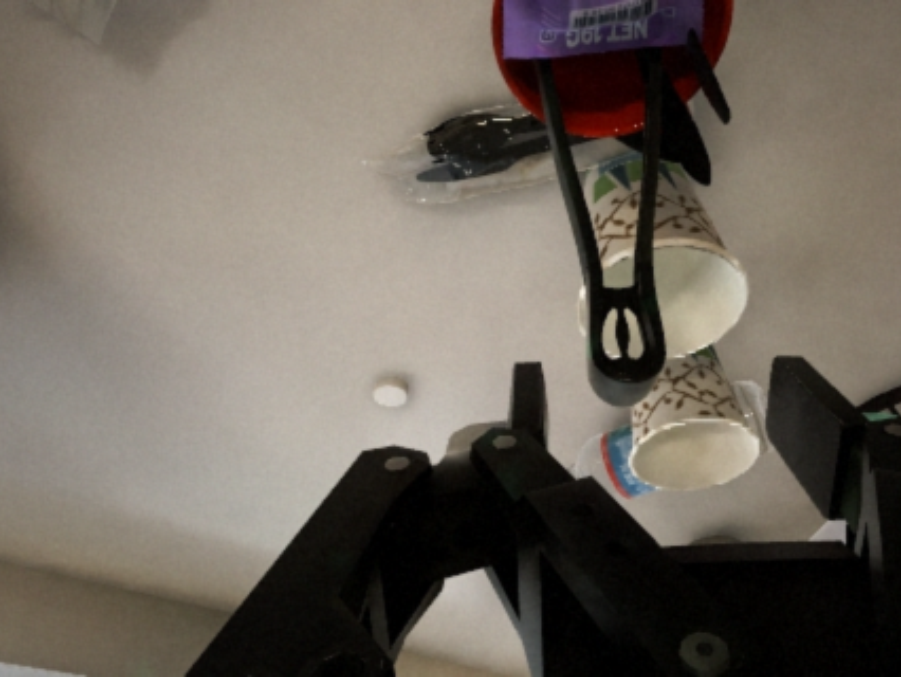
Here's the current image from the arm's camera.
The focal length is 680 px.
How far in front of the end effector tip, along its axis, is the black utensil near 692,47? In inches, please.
4.4 in
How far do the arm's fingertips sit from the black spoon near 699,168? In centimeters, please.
11.6 cm
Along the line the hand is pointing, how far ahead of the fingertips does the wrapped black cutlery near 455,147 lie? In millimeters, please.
244 mm
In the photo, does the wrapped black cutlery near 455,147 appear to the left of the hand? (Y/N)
Y
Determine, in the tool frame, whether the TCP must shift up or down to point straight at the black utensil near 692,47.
up
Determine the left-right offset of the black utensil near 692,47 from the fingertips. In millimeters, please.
right: 30 mm
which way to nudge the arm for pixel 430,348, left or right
left
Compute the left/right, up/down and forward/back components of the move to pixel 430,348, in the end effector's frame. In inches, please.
left: 4.2 in, down: 4.9 in, forward: 13.6 in
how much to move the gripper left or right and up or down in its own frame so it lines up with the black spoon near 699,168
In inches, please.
right: 1.3 in, up: 1.7 in
